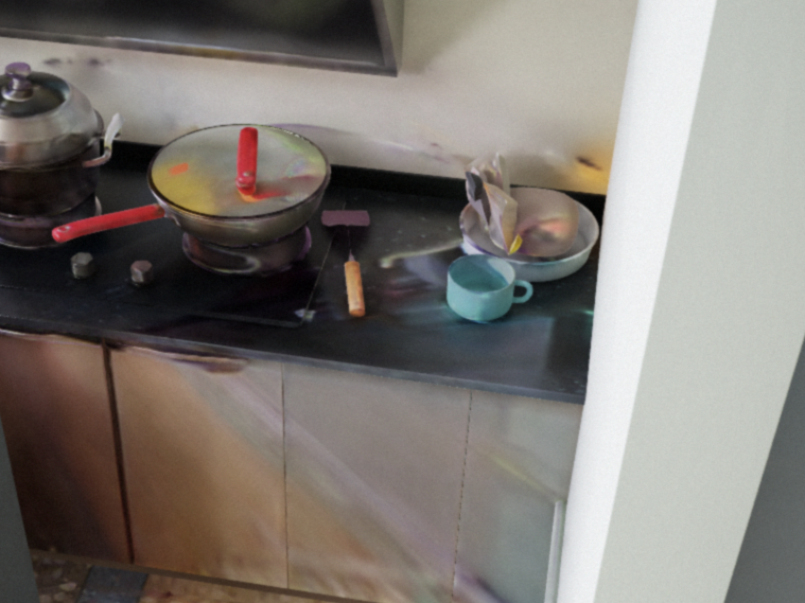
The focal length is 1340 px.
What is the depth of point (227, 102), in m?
2.601
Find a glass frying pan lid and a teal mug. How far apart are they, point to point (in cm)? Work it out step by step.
Glass frying pan lid: at (178, 174), depth: about 235.5 cm
Teal mug: at (478, 288), depth: about 240.9 cm
Offset across the image: about 56.8 cm
Depth offset = 240.9 - 235.5 = 5.4 cm
Total distance = sqrt(offset across the image^2 + depth offset^2) = sqrt(56.8^2 + 5.4^2) = 57.1 cm
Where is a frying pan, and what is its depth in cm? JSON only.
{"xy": [248, 228], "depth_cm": 230.4}
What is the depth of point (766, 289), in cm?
103.2
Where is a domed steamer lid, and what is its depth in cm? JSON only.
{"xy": [5, 119], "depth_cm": 233.6}
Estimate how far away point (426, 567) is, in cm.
257.4
